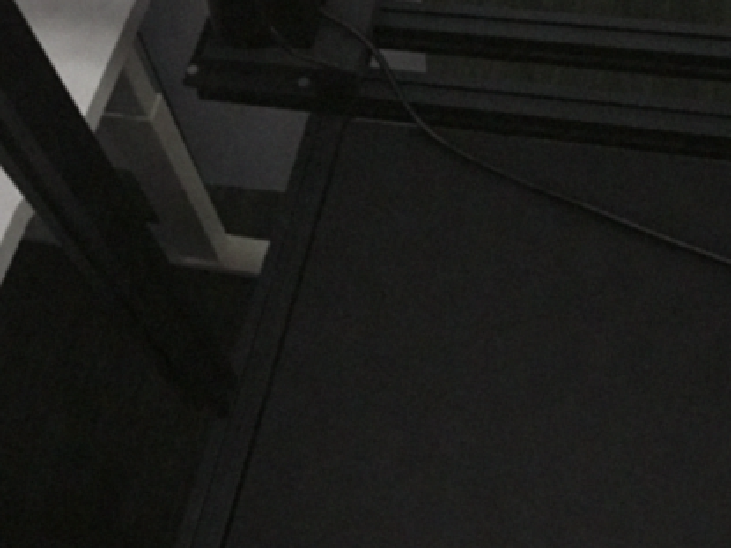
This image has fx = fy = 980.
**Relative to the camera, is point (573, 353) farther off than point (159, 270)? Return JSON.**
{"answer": true}

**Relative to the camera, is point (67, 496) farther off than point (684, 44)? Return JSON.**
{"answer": true}

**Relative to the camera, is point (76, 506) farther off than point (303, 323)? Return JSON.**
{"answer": true}

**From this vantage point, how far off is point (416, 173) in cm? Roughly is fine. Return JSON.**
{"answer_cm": 75}

